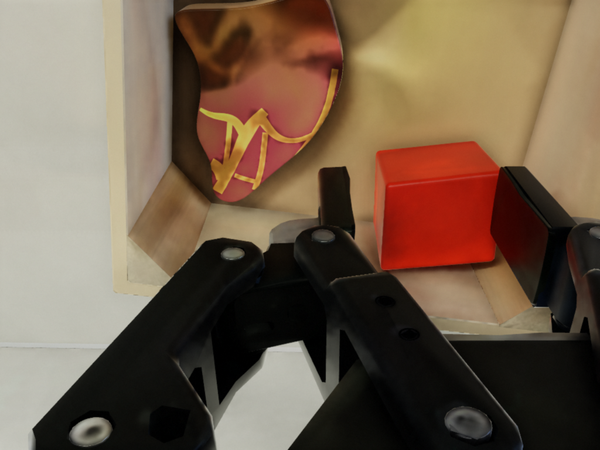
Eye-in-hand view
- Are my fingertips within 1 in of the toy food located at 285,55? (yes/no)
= no
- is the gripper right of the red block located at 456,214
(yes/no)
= no
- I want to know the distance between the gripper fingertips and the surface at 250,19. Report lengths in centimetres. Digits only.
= 7.3
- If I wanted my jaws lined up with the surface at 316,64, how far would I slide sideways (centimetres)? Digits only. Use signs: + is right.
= -2.8
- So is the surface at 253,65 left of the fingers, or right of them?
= left
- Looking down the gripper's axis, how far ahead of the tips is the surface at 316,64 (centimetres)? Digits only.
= 3.3
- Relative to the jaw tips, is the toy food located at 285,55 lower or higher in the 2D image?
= higher
